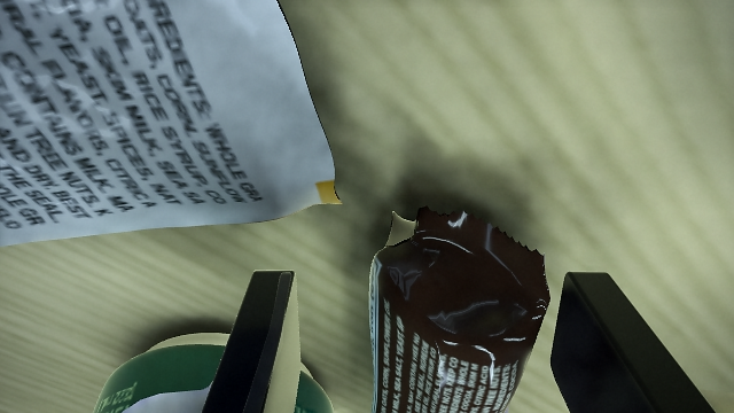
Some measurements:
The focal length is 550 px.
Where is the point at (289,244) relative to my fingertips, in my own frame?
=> You'd move 26 mm to the left, 6 mm up and 14 mm forward.
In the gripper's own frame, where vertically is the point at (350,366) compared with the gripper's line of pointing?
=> Should be 36 mm down.
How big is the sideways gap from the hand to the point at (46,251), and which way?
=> Approximately 76 mm to the left.
